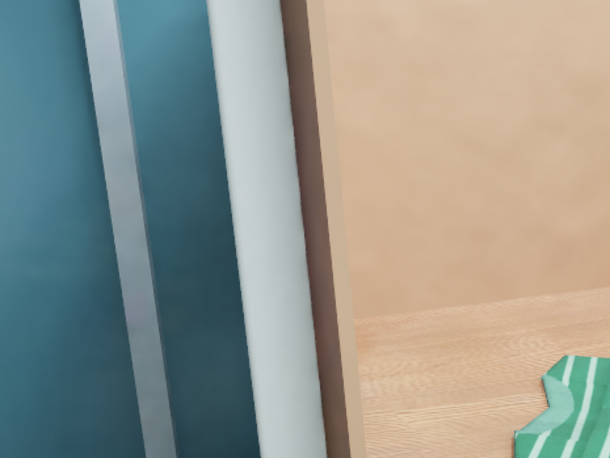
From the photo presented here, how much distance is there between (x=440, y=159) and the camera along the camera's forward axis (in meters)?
1.055

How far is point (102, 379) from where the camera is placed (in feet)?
3.951

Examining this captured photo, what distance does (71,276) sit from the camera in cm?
116.7

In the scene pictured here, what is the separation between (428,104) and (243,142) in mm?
860

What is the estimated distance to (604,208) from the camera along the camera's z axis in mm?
1106

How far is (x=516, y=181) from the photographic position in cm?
107.9

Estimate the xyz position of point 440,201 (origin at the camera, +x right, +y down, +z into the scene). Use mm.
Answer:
(233, -50, 1066)

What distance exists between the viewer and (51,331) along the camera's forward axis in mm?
1176

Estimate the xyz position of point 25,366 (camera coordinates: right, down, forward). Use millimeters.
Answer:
(-572, 278, 1178)

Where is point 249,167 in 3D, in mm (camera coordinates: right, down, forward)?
(-23, -25, 233)

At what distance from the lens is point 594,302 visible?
1.046 meters

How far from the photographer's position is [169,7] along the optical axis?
1.126 meters

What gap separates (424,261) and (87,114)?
2.282 ft

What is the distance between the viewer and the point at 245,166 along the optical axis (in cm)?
23.3

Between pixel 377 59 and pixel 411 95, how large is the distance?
8.4 centimetres

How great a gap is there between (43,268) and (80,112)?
318 mm

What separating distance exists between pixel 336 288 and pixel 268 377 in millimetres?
55
